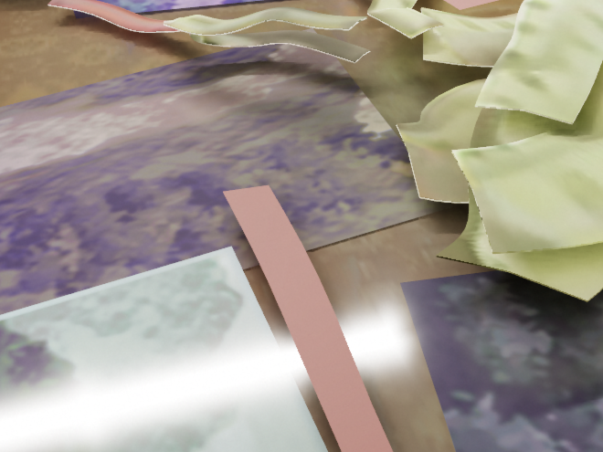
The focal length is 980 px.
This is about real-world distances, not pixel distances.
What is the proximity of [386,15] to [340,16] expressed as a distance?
2.7 cm

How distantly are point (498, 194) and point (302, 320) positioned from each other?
4.6 centimetres

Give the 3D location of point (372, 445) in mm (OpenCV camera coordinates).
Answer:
(12, 37, 165)

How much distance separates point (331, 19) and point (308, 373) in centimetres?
11.2

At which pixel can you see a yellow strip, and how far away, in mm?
[549, 188], 196 mm

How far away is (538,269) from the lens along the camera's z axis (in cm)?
19.5

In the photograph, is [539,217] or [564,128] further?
[564,128]

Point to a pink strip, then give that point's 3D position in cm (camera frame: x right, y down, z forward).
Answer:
(94, 9), at (-6.7, -7.1, 31.9)

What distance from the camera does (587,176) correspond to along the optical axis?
0.199 m

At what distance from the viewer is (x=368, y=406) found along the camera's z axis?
0.172 metres

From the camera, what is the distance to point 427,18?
278mm

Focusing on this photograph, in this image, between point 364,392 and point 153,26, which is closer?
point 364,392

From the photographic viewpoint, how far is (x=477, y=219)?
0.209m

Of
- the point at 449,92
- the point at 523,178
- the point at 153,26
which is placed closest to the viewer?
the point at 523,178

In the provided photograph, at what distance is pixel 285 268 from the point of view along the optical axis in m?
0.204

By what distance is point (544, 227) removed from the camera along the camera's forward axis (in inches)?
7.37

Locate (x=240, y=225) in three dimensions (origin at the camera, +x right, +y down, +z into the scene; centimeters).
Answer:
(-1.3, 0.0, 21.7)

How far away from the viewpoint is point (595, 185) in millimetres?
197
